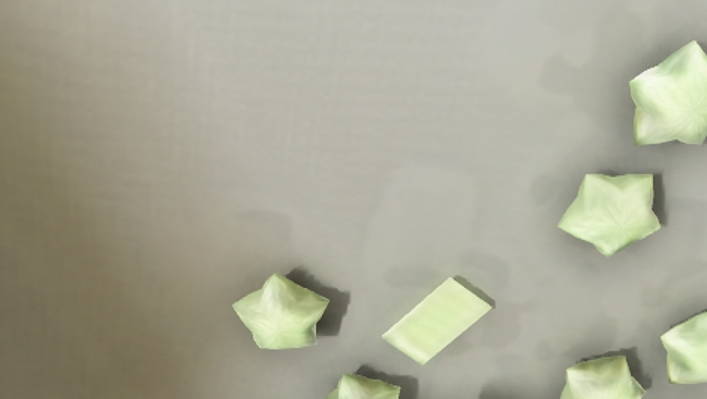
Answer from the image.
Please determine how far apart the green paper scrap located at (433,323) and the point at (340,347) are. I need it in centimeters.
~1.8 cm

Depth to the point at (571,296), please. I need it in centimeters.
~12.9 cm

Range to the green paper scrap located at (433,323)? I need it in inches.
~5.1 in

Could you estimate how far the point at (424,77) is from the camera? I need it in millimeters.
~110 mm

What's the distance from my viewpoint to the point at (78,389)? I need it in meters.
~0.139 m

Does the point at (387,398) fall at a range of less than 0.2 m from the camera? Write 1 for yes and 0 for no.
1

